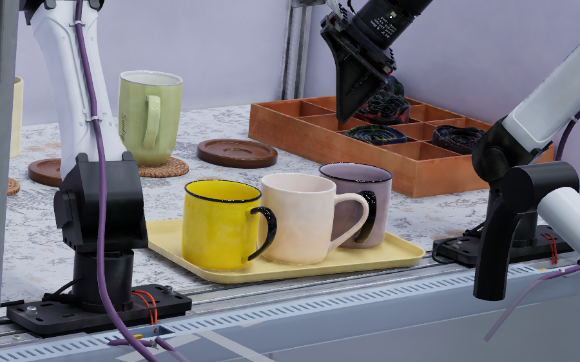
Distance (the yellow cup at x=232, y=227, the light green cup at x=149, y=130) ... 1.4 feet.
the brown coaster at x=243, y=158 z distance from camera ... 10.5 feet.
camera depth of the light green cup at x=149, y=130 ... 10.1 feet.
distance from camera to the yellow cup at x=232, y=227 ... 8.9 feet.
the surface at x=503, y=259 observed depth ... 6.8 feet.
